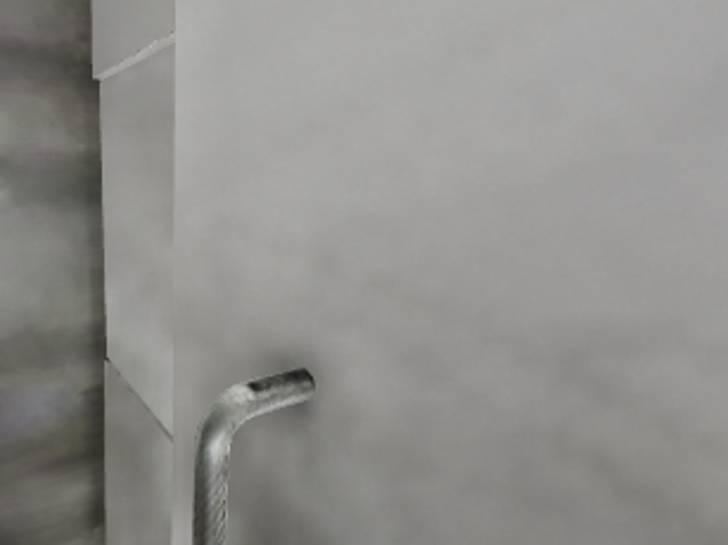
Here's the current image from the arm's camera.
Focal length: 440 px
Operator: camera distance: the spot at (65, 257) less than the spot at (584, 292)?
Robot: No
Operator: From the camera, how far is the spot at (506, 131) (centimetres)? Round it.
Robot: Approx. 8 centimetres
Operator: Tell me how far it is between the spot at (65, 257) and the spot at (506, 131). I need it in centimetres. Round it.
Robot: Approx. 79 centimetres
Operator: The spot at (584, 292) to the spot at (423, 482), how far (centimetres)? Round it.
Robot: Approx. 5 centimetres
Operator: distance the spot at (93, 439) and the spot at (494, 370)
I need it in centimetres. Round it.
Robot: Approx. 94 centimetres
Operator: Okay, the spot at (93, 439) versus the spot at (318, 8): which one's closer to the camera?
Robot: The spot at (318, 8)
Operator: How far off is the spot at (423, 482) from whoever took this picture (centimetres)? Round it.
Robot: Approx. 9 centimetres
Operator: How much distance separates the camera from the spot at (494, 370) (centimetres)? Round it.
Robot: Approx. 8 centimetres
